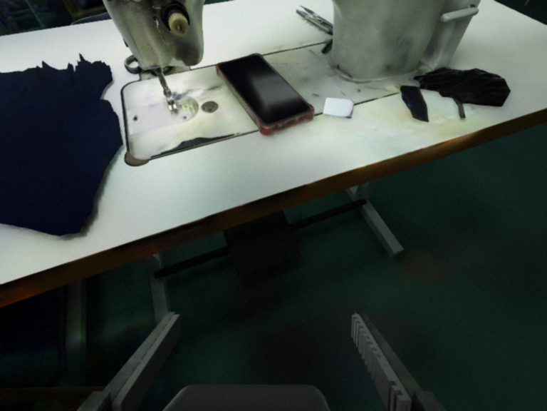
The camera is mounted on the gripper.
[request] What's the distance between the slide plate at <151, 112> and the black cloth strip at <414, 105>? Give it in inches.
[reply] 15
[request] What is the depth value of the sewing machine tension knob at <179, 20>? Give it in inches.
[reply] 9
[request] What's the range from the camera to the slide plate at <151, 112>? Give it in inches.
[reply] 15
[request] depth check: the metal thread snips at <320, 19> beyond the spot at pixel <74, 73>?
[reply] Yes.
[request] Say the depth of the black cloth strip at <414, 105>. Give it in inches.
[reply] 15
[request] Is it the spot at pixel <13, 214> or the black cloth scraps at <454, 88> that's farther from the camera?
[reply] black cloth scraps at <454, 88>
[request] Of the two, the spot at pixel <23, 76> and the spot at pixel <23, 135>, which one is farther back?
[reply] spot at pixel <23, 76>
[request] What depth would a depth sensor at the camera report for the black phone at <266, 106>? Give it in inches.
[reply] 14
